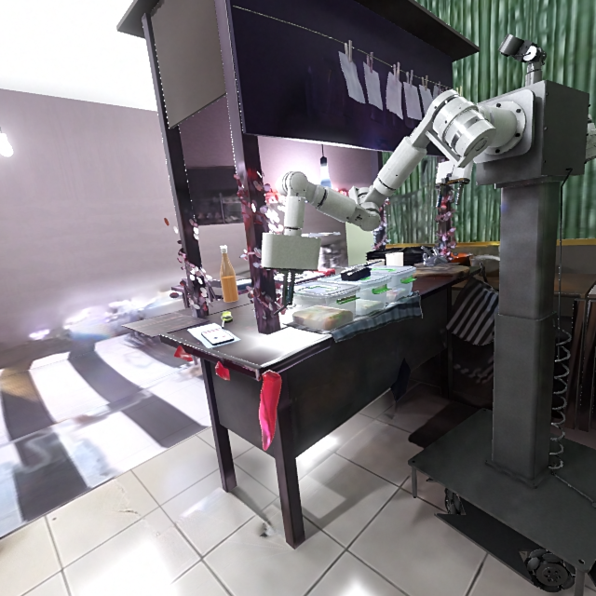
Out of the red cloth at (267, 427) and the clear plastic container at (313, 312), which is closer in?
The red cloth

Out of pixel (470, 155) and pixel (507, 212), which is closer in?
Pixel (470, 155)

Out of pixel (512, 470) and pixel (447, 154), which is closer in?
Pixel (447, 154)

